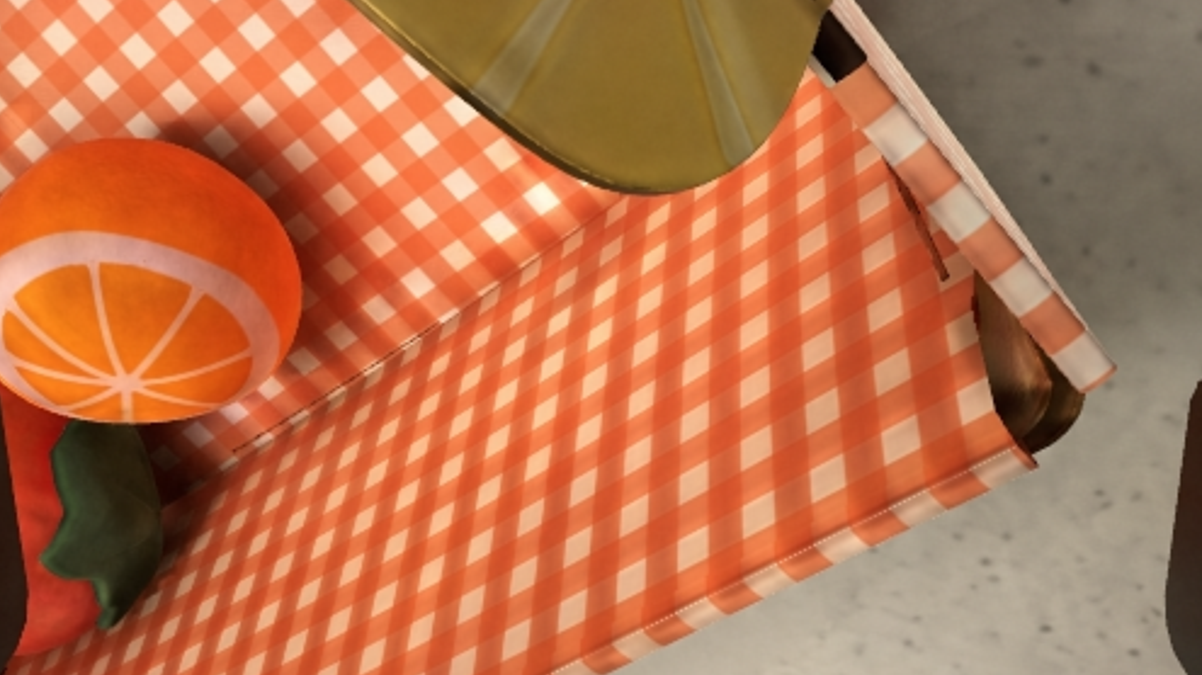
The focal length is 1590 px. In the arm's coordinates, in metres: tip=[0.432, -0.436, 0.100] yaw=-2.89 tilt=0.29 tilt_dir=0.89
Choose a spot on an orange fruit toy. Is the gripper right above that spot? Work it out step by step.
Orange fruit toy: at (86, 270)
Going straight down, the gripper lands at: (778, 16)
Offset right in the picture ≈ -0.108 m
Offset up in the picture ≈ -0.049 m
Picture right, in the arm's axes = (cos(yaw), sin(yaw)) = (cos(-2.89), sin(-2.89)) = (-0.969, -0.249)
Picture up, in the arm's axes = (-sin(yaw), cos(yaw)) = (0.249, -0.969)
Move = offset right * picture right + offset up * picture up = -0.108 * (-0.969, -0.249) + (-0.049) * (0.249, -0.969) = (0.092, 0.074) m
New position = tip + move = (0.432, -0.436) + (0.092, 0.074) = (0.524, -0.362) m
Distance to move = sqrt(0.092^2 + 0.074^2) = 0.118 m
Lined up (within 0.02 m)? 0.118 >= 0.02, so no
